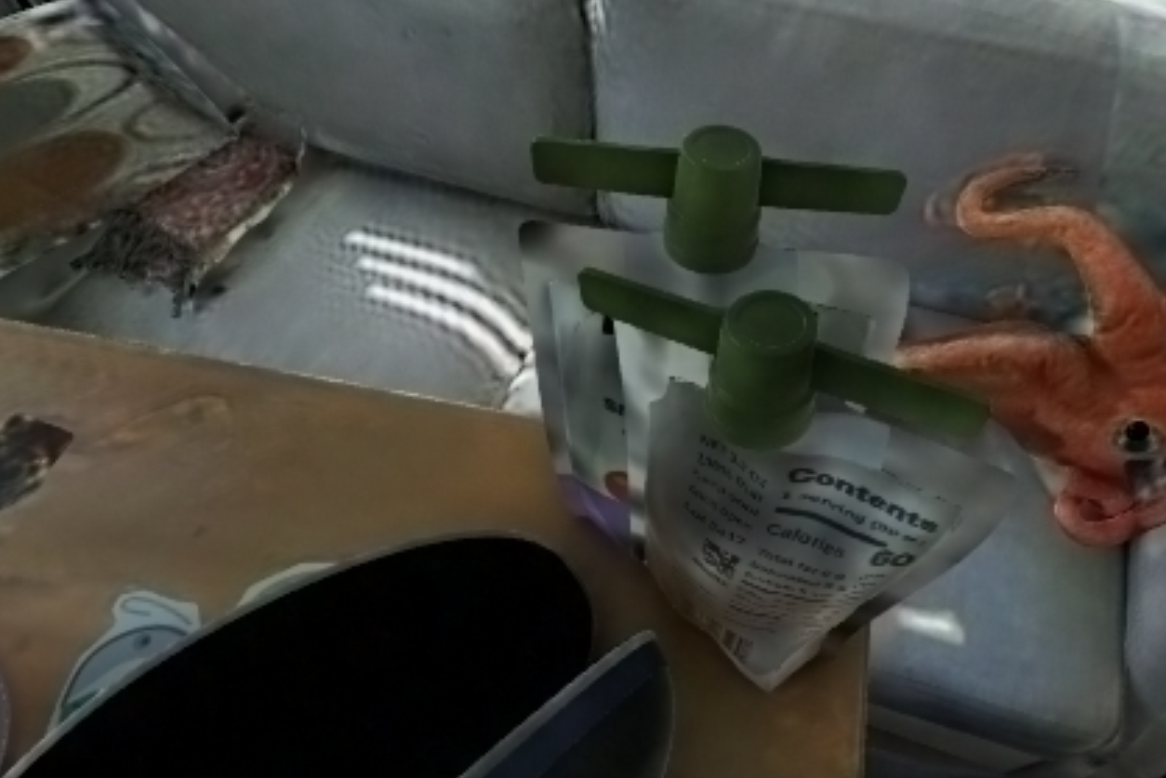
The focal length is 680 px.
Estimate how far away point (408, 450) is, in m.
0.235
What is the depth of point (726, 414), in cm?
10.5
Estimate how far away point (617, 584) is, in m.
0.211
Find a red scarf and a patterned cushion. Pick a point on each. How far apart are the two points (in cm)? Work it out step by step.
Red scarf: at (199, 207), depth ~ 102.2 cm
Patterned cushion: at (18, 151), depth ~ 91.5 cm
Gap across the image ~ 17.2 cm
Depth gap = 102.2 - 91.5 = 10.7 cm
Total distance = sqrt(gap across the image**2 + depth gap**2) = sqrt(17.2**2 + 10.7**2) = 20.3 cm
